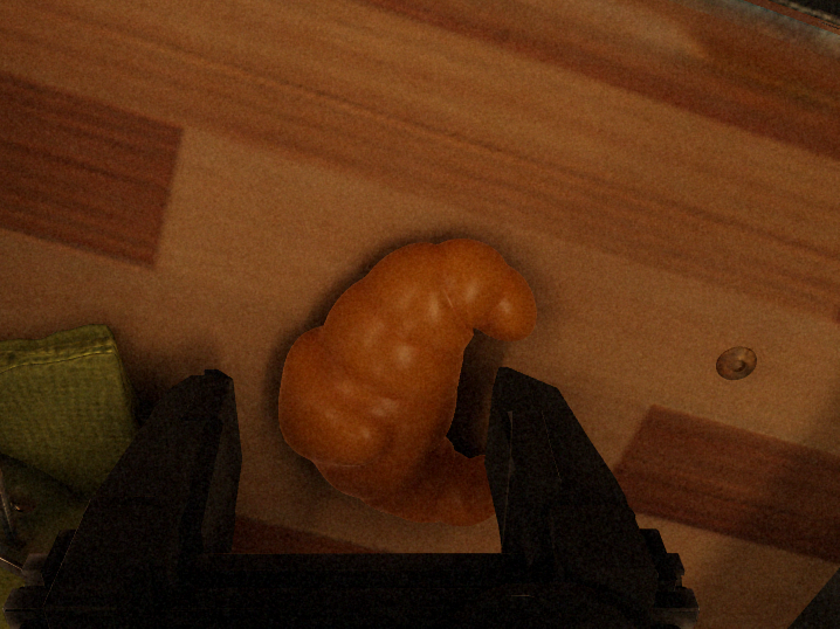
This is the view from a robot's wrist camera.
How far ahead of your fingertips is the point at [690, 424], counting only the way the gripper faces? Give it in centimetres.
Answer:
1.4 centimetres
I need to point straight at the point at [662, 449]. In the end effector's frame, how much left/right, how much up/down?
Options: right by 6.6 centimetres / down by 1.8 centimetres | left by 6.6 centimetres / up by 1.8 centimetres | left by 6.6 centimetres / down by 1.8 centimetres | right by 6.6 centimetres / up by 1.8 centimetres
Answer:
right by 6.6 centimetres / down by 1.8 centimetres
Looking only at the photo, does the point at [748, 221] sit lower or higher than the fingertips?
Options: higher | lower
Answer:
higher
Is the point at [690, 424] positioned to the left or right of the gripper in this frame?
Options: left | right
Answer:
right
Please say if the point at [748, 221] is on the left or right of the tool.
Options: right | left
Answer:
right
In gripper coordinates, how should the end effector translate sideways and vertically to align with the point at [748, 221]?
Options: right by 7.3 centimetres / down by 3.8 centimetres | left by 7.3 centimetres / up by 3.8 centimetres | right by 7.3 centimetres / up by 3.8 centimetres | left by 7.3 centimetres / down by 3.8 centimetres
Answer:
right by 7.3 centimetres / up by 3.8 centimetres
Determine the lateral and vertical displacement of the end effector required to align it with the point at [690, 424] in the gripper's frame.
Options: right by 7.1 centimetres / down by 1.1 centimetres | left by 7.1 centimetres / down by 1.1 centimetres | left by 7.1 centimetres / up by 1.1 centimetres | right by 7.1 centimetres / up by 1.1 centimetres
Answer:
right by 7.1 centimetres / down by 1.1 centimetres
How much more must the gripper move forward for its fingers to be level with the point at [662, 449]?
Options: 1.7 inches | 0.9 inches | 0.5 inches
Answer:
0.5 inches
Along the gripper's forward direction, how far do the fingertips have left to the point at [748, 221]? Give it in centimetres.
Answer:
1.4 centimetres
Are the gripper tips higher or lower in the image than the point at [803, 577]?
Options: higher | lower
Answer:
higher
